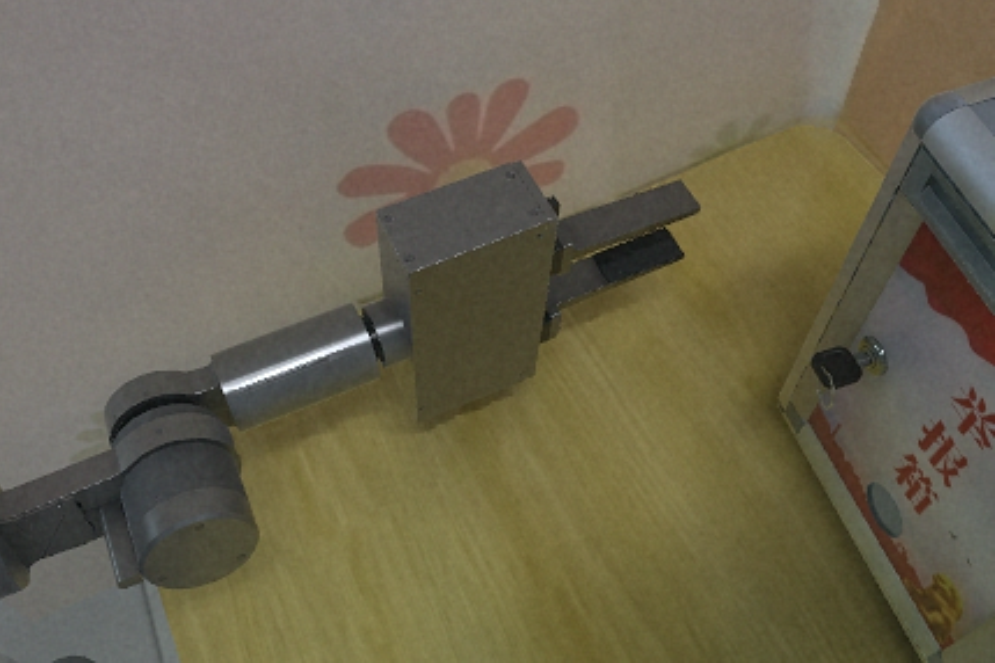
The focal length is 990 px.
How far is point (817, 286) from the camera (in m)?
0.699
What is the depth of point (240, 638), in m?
0.608
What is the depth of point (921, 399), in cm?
48.1
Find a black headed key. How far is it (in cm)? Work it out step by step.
Position in the image: (836, 372)
Opposite edges: (816, 352), (848, 384)
Apparent size = sqrt((848 - 816)**2 + (384 - 352)**2) = 45 px
True size ~ 2.2 cm
Distance = focal length * true size / apparent size = 990 * 2.2 / 45 = 48.4 cm
